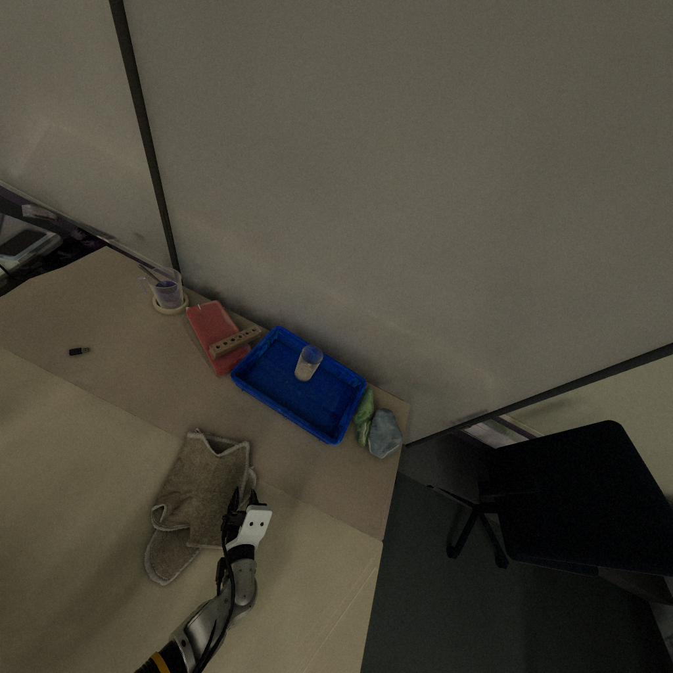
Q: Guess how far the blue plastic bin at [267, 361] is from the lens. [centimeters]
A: 78.5
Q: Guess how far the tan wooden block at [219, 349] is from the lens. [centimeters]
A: 68.2
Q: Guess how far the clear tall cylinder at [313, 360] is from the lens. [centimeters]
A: 77.4
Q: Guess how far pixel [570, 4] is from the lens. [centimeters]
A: 31.3
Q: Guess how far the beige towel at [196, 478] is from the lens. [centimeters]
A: 53.1
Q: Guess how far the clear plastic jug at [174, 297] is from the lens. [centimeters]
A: 73.9
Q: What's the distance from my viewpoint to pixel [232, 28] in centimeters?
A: 41.5
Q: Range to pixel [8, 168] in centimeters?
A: 105.4
